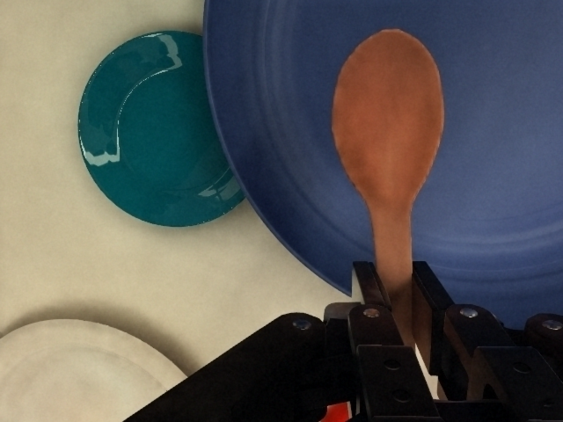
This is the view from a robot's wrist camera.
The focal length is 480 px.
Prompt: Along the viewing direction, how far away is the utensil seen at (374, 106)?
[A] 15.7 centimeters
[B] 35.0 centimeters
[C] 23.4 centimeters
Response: A

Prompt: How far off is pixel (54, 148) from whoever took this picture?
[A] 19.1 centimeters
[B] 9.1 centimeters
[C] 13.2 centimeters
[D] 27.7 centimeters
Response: D

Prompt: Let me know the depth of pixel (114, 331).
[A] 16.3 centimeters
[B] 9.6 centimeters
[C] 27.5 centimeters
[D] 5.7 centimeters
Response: C

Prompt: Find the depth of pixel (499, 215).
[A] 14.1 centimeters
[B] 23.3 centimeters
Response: B

